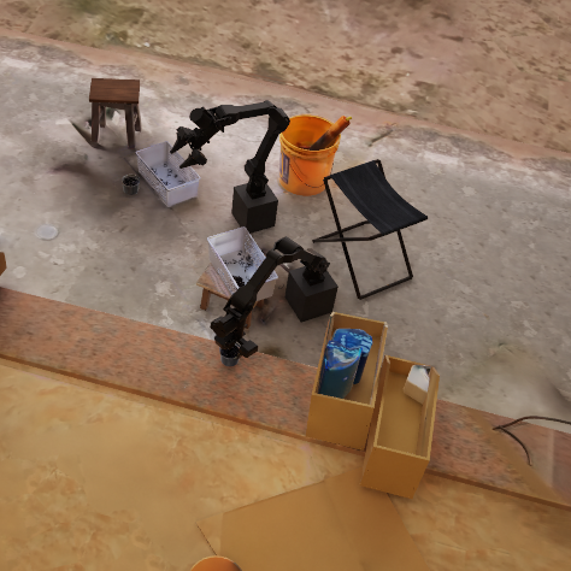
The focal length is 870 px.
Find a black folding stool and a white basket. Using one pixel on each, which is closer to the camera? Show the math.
Black folding stool: at (371, 202), depth ~ 335.8 cm
White basket: at (159, 156), depth ~ 389.8 cm
Comparison: 335.8 < 389.8
Closer: black folding stool
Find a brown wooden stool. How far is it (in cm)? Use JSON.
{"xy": [107, 98], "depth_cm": 379.5}
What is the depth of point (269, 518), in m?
2.765
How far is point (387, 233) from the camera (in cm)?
321.7
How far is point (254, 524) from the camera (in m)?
2.748
